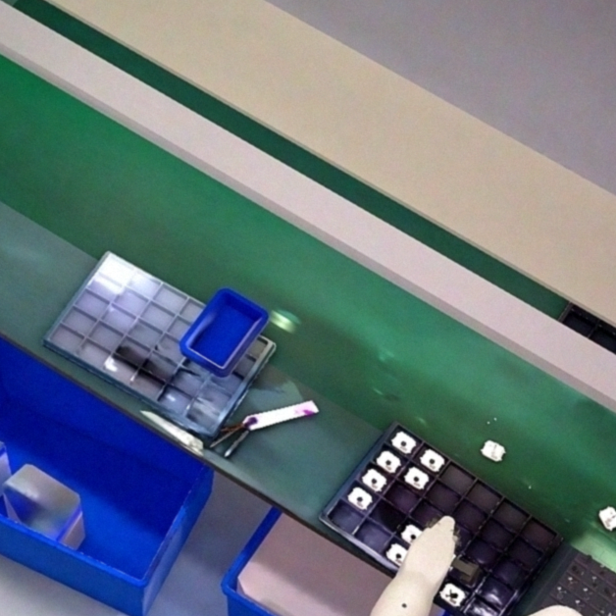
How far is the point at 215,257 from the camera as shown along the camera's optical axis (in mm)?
4563

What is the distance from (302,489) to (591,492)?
0.666 metres

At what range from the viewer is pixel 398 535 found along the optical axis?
167.26 inches

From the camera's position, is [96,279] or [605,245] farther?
[96,279]

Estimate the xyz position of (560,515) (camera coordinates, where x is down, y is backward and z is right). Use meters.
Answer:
(0.473, -4.314, 0.576)

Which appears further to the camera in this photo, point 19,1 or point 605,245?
point 19,1

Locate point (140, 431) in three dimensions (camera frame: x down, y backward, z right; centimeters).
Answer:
(32.2, -494.8, -43.8)

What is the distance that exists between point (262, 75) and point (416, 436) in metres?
0.984

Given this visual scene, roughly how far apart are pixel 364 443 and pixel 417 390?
0.188 metres

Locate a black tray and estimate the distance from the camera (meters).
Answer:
[507,539], 4.260 meters

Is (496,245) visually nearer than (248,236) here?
Yes

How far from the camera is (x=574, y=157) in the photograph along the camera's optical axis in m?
5.641

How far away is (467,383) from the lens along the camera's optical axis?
4.451 metres

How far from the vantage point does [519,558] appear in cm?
424.0

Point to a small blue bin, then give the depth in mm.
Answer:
(209, 349), 4410 mm

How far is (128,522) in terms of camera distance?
5.029m

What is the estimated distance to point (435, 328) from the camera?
4.512m

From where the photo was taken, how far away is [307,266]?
14.986 feet

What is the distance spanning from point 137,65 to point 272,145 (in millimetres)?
412
